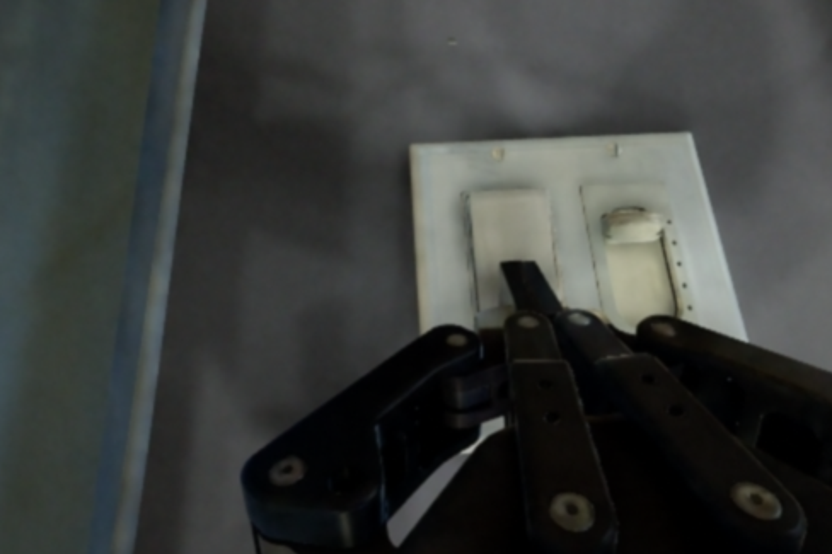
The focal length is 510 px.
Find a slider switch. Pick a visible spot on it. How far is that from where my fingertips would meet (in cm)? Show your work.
Where the fingertips would meet: pixel (516, 289), depth ≈ 17.1 cm
Slider switch: pixel (611, 227), depth ≈ 18.5 cm
Ahead = object depth - fingertip depth = 18.5 - 17.1 = 1.4 cm
Right of the fingertips ≈ 3.7 cm
Down from the fingertips ≈ -2.1 cm
Total distance = √(ahead² + right² + down²) = √(1.4² + 3.7² + (-2.1)²) = 4.5 cm
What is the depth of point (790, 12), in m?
0.236
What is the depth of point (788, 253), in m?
0.195
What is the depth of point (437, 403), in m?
0.122
